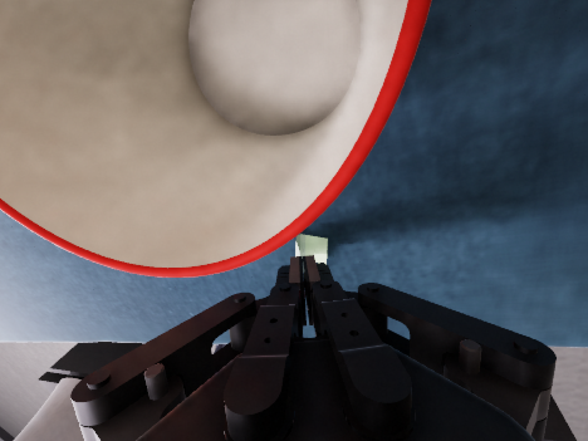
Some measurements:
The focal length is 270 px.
Question: Under 16 centimetres from the camera, point <550, 352>?
1) Yes
2) No
Answer: 1)

Question: Depth order question: does point <261, 354> come after point <174, 23> going away from the camera?
1) No
2) Yes
Answer: 1)

Question: Are the camera and point <326, 395> separated by more than 3.1 centimetres?
1) No
2) Yes
Answer: 2)

Question: Estimate depth: point <538, 421>.
1) 12.9 centimetres
2) 6.7 centimetres
Answer: 2)

Question: Depth estimate for point <180, 191>, please.
1) 5.5 centimetres
2) 9.5 centimetres
Answer: 2)

Question: Where along the depth axis is point <175, 357>, counting from the camera?
1) 8.0 centimetres
2) 16.9 centimetres
3) 35.5 centimetres
Answer: 1)

Question: How much distance lies between point <180, 191> and point <326, 395>, point to point?
1) 60.7 centimetres
2) 30.5 centimetres
3) 7.7 centimetres
4) 15.3 centimetres
Answer: 3)

